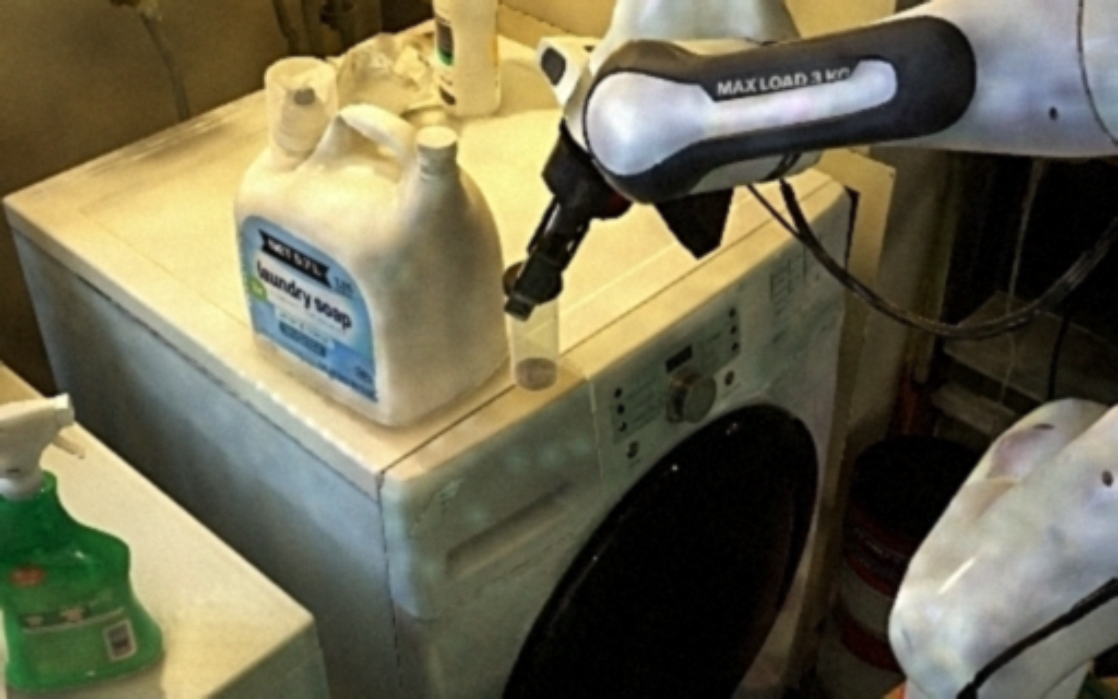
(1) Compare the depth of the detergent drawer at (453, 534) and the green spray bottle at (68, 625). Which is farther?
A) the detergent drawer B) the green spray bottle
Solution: A
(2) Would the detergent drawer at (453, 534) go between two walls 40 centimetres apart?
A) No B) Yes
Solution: B
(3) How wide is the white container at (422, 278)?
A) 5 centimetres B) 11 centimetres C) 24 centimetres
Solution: C
